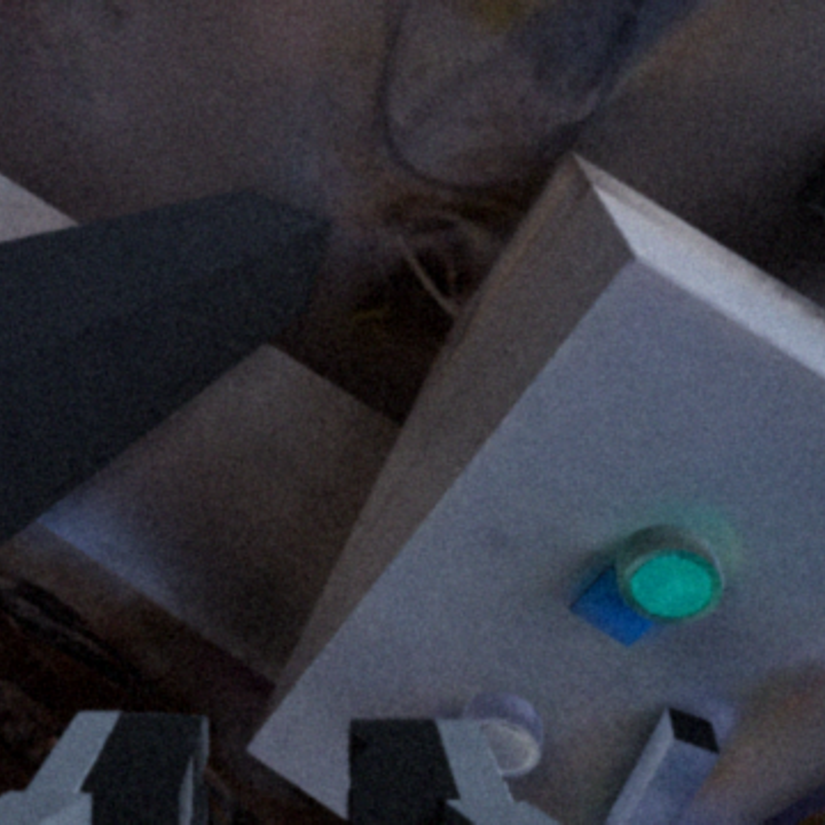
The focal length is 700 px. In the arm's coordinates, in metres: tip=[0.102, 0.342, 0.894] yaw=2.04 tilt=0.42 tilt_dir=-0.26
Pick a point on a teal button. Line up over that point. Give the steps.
Teal button: at (681, 580)
Going straight down, the gripper lands at: (527, 182)
Gap right in the image ≈ 0.076 m
Gap up in the image ≈ -0.052 m
Image right, in the arm's axes = (cos(yaw), sin(yaw)) = (cos(2.04), sin(2.04)) = (-0.452, 0.892)
Image up, in the arm's axes = (-sin(yaw), cos(yaw)) = (-0.892, -0.452)
Move = gap right · image right + gap up · image up = 0.076 · (-0.452, 0.892) + (-0.052) · (-0.892, -0.452) = (0.012, 0.091) m
Target = tip + move = (0.102, 0.342) + (0.012, 0.091) = (0.114, 0.433) m
Distance to move = √(0.012² + 0.091²) = 0.092 m
Already lined up (within 0.02 m)? 0.092 ≥ 0.02, so no
